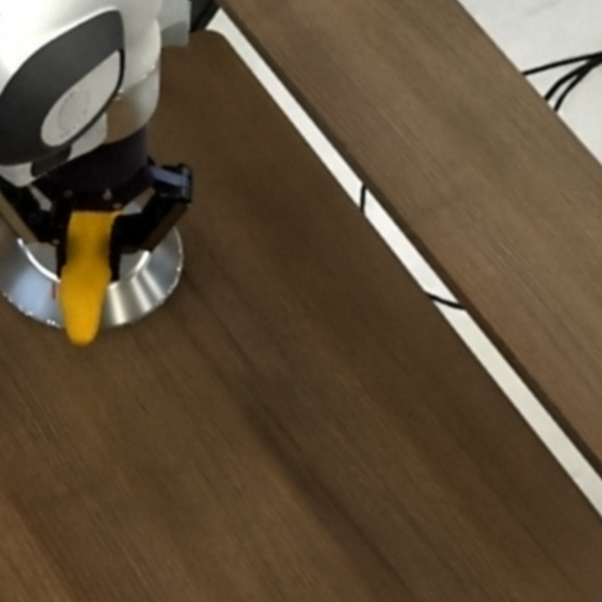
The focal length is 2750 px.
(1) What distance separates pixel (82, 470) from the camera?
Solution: Pixel (82, 470) appears at a camera distance of 1.83 m.
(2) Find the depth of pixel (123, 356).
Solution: The camera sees pixel (123, 356) at a depth of 1.89 m.
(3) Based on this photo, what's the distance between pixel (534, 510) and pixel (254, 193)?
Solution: The actual distance between pixel (534, 510) and pixel (254, 193) is close to 0.32 m.
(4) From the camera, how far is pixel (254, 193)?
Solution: From the lens, pixel (254, 193) is about 1.99 m away.
